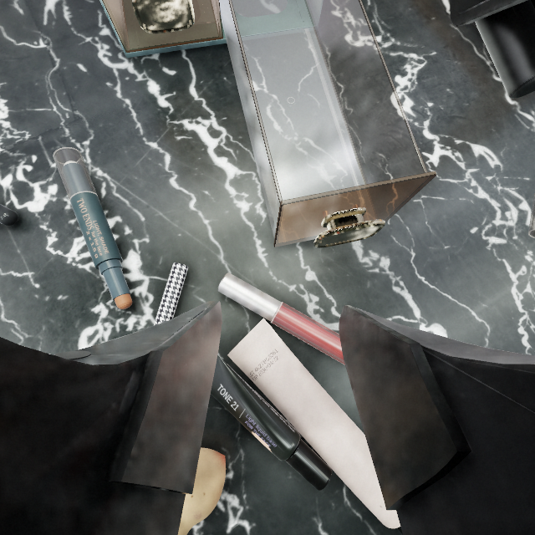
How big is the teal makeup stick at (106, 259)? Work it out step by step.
Physical span ≈ 8.2 cm
Edge pixels: (81, 193), (126, 308)
Span in pixels = √((126 − 81)² + (308 − 193)²) = 123 px
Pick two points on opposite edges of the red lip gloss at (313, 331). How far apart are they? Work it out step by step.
Physical span ≈ 1.5 cm
Edge pixels: (307, 343), (319, 322)
Span in pixels = √((319 − 307)² + (343 − 322)²) = 24 px
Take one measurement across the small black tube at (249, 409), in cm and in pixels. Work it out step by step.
Physical span ≈ 1.9 cm
Edge pixels: (239, 421), (261, 397)
Span in pixels = √((261 − 239)² + (421 − 397)²) = 33 px
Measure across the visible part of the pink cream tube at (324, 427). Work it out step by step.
Physical span ≈ 2.6 cm
Edge pixels: (309, 442), (343, 411)
Span in pixels = √((343 − 309)² + (442 − 411)²) = 46 px
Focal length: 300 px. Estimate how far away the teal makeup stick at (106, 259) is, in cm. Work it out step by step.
Distance from the camera = focal length × physical span / span in pixels = 300 × 8.2 / 123 = 20.0 cm
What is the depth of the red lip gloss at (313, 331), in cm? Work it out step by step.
Distance from the camera = focal length × physical span / span in pixels = 300 × 1.5 / 24 = 18.8 cm
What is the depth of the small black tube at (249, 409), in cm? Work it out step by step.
Distance from the camera = focal length × physical span / span in pixels = 300 × 1.9 / 33 = 17.3 cm
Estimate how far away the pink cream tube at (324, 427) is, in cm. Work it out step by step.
Distance from the camera = focal length × physical span / span in pixels = 300 × 2.6 / 46 = 17.0 cm
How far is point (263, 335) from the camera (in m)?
0.181
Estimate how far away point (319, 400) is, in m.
0.167
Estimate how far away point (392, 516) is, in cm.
15.3
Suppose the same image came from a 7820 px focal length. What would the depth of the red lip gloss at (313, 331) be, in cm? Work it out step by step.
Distance from the camera = focal length × physical span / span in pixels = 7820 × 1.5 / 24 = 488.8 cm
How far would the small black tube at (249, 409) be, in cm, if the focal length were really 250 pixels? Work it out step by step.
Distance from the camera = focal length × physical span / span in pixels = 250 × 1.9 / 33 = 14.4 cm
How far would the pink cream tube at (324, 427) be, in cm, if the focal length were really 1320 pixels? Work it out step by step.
Distance from the camera = focal length × physical span / span in pixels = 1320 × 2.6 / 46 = 74.6 cm
